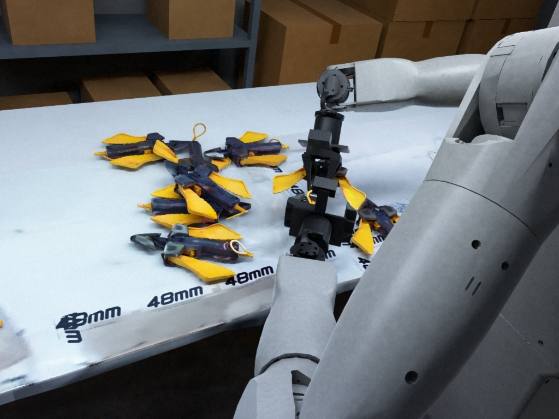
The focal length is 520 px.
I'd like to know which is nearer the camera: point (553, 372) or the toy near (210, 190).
point (553, 372)
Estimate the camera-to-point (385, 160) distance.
4.9 feet
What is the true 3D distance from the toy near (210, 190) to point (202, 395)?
2.6 feet
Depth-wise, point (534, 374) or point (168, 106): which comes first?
point (534, 374)
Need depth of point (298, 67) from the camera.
8.2 feet
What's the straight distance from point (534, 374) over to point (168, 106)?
4.0 feet
